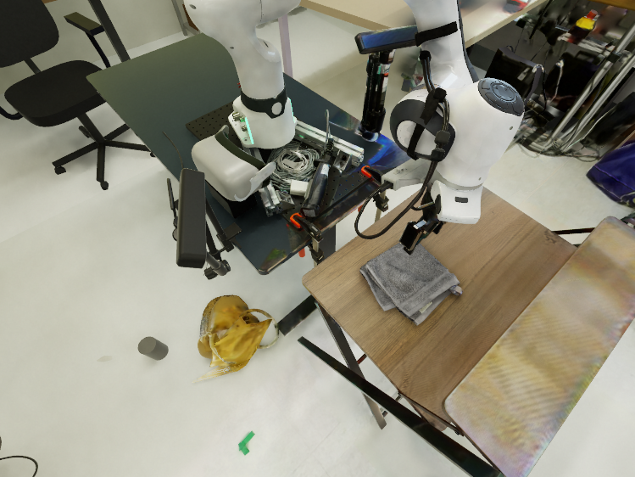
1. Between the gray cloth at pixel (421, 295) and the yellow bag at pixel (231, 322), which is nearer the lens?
The gray cloth is nearer.
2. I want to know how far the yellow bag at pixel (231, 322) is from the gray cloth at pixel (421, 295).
I'd say 35.1in.
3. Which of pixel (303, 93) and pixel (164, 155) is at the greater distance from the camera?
Farther: pixel (303, 93)
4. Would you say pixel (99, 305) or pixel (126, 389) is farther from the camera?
Pixel (99, 305), I'd say.
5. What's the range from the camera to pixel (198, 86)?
It's roughly 47.8in from the lens.
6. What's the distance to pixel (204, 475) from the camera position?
Pixel (204, 475) sits about 43.0in away.
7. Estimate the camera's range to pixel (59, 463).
The camera is 44.5in from pixel (59, 463).
